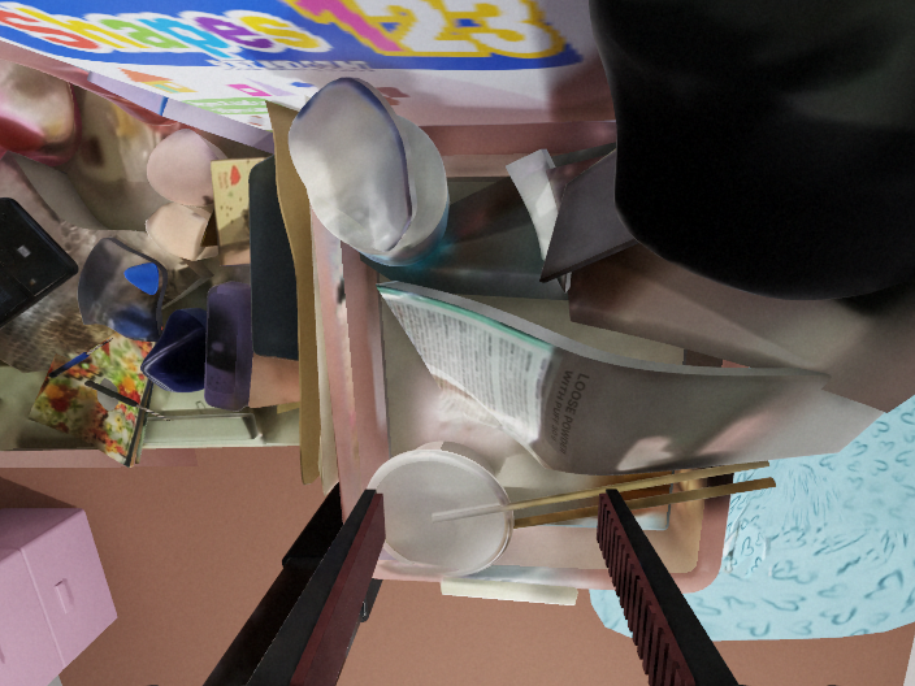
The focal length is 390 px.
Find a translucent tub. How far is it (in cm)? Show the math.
Position in the image: (467, 541)
Edge pixels: (424, 444), (461, 575)
Size in pixels = √((461 − 424)² + (575 − 444)²) = 136 px
True size ≈ 7.8 cm
Depth = focal length × true size ÷ size in pixels = 390 × 7.8 ÷ 136 = 22.4 cm
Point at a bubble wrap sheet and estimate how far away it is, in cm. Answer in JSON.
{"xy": [30, 343], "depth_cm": 34.9}
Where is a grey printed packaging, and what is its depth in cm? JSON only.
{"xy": [715, 416], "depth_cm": 15.5}
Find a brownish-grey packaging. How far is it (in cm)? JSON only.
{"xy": [892, 326], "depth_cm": 12.3}
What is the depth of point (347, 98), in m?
0.135
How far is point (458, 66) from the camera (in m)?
0.138
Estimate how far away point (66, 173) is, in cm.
33.0
